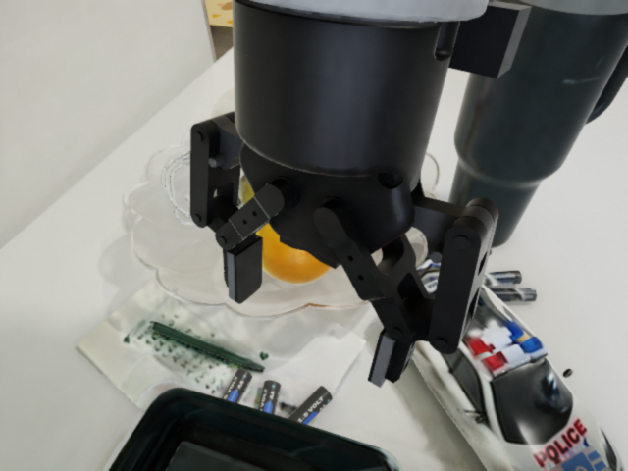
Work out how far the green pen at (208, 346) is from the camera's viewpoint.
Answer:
361 millimeters.
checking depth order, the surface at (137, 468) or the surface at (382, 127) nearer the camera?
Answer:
That's the surface at (382, 127).
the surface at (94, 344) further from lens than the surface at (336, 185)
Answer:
yes
